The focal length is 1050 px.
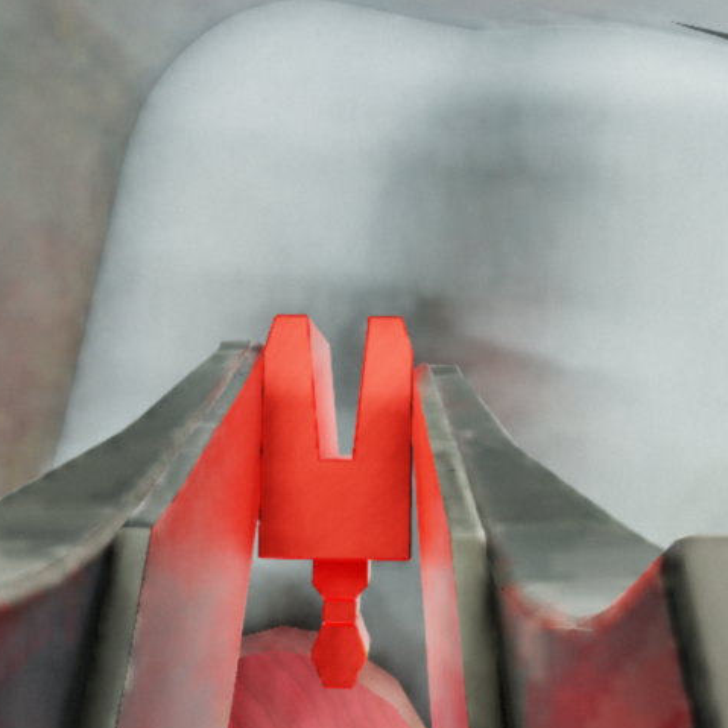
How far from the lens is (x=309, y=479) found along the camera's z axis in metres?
0.138

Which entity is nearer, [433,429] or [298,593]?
[433,429]

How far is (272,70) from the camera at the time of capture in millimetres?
204

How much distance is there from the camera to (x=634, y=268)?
0.575 ft

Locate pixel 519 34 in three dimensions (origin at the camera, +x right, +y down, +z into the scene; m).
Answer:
(0.028, -0.059, 0.187)

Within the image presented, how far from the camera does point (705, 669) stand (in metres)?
0.033

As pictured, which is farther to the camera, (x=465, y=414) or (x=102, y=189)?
(x=102, y=189)

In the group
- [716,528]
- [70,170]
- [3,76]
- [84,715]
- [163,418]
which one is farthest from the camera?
[716,528]

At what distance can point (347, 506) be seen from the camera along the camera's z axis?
0.453ft

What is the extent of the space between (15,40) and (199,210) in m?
0.063

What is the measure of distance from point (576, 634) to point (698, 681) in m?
0.017

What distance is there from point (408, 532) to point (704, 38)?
9.8 centimetres

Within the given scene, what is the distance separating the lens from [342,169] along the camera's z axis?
0.207 meters

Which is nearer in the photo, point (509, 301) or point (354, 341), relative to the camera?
point (509, 301)

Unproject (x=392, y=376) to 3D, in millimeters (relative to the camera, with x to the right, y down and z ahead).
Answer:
(4, 2, 139)

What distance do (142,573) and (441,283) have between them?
0.120 meters

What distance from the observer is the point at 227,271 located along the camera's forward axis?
208 millimetres

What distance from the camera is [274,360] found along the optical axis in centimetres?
14.0

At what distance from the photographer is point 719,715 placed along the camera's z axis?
3.2cm

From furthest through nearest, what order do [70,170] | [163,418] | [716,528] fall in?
[716,528] → [70,170] → [163,418]

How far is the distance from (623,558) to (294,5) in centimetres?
14.8

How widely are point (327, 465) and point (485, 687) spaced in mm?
64

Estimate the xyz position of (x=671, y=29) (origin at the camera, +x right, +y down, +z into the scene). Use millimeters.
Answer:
(51, -56, 173)
